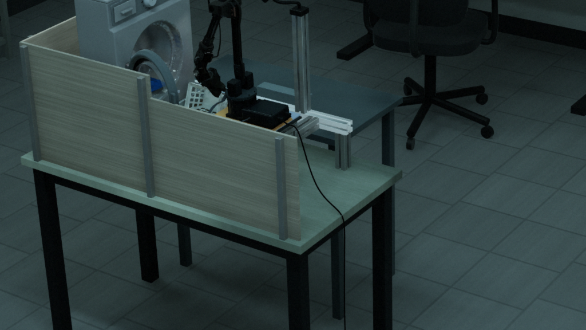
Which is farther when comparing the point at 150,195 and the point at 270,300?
the point at 270,300

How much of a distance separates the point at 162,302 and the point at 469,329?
3.748 feet

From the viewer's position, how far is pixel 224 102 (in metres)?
4.849

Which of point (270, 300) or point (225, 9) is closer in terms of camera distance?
point (225, 9)

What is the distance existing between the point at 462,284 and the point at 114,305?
1.299m

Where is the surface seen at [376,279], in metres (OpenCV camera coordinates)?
(0.278, 0.381, 4.901)

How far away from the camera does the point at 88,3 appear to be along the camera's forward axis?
4531 millimetres

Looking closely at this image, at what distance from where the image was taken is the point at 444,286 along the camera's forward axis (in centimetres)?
549.7

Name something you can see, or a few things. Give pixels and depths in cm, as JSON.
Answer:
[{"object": "washing machine soap drawer", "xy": [119, 15], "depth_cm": 453.7}]

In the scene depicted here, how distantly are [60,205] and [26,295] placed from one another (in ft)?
2.319

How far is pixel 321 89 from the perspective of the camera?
5.334 m

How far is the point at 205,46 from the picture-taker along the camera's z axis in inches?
179.77

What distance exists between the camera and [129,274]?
5653 mm

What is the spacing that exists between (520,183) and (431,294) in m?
0.973

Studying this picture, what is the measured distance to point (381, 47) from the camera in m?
6.472

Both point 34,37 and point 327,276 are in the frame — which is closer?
point 34,37

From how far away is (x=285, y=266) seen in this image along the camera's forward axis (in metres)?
5.663

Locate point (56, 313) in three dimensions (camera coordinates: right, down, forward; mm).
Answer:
(-834, 523, 5189)
